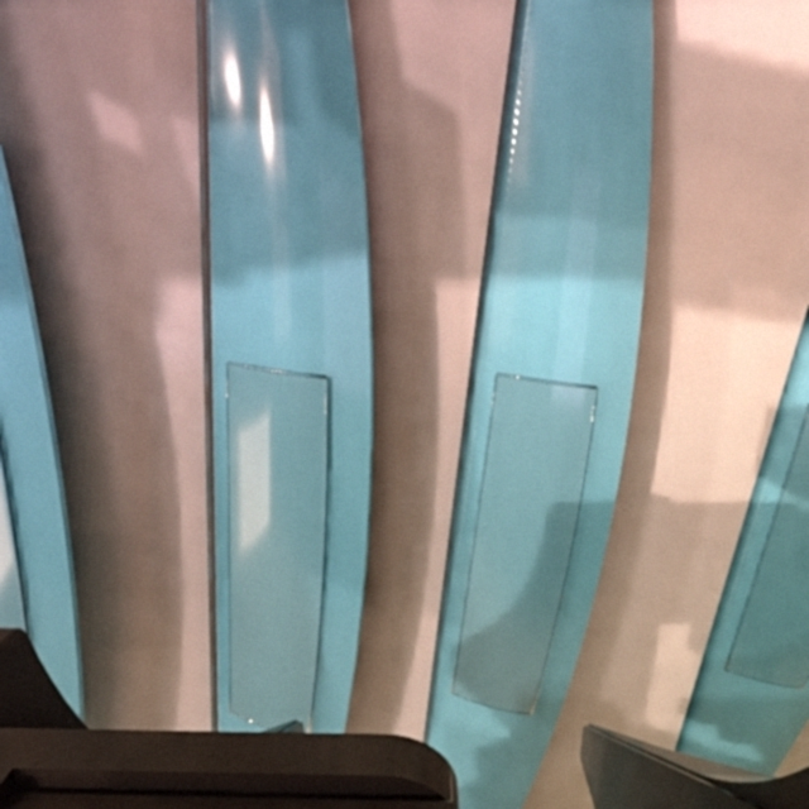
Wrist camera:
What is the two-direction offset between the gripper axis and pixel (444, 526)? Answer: right by 2 mm; up by 30 mm
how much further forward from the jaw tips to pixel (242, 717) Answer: 31 mm
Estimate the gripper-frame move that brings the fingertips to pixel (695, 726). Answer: right by 116 mm; down by 81 mm; forward by 78 mm
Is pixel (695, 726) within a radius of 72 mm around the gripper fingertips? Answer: no
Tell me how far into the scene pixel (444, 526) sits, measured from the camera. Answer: 186 mm
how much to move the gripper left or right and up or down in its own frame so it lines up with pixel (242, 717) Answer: left by 66 mm; down by 31 mm
